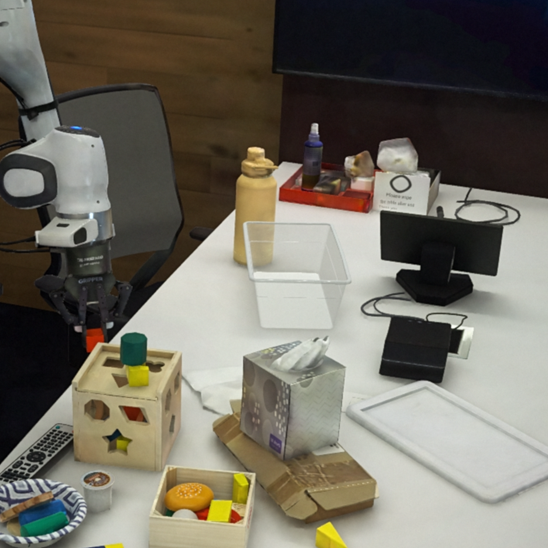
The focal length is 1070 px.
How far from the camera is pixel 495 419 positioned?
1.821 m

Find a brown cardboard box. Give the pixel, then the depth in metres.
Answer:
[324, 470], 1.569 metres

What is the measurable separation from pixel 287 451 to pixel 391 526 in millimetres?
185

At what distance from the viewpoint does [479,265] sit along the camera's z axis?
2334 mm

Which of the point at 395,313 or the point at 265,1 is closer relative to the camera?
the point at 395,313

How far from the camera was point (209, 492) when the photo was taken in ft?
4.948

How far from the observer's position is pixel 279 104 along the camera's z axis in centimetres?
341.8

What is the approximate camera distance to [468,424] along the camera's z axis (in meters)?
1.812

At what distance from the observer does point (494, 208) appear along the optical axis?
114.80 inches

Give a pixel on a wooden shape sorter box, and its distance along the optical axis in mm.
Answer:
(154, 440), 1614 mm

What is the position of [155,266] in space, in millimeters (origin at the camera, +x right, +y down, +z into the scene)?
(-336, -21, 3037)

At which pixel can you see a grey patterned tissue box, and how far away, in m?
(279, 419), 1.573 m

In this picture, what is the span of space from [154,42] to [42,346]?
1.101 meters

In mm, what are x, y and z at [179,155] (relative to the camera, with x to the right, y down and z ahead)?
(-317, -394, 3581)

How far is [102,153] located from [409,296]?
2.892ft

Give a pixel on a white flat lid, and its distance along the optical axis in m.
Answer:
(469, 457), 1.716 m

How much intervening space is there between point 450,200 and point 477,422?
123.6 cm

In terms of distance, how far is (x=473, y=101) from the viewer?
3.009 m

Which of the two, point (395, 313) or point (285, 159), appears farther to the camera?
point (285, 159)

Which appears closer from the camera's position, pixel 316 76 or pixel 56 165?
pixel 56 165

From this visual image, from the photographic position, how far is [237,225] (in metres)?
2.421

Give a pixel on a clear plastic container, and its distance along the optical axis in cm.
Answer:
(319, 272), 241.0 cm
